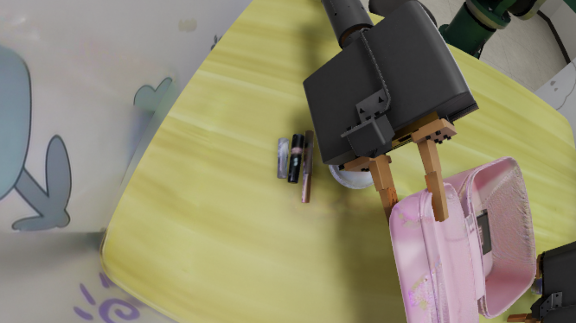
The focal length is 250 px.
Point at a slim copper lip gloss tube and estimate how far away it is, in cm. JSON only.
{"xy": [306, 164], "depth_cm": 30.2}
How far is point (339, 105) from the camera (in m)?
0.207
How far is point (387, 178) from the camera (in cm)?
18.5
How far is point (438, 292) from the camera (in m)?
0.115
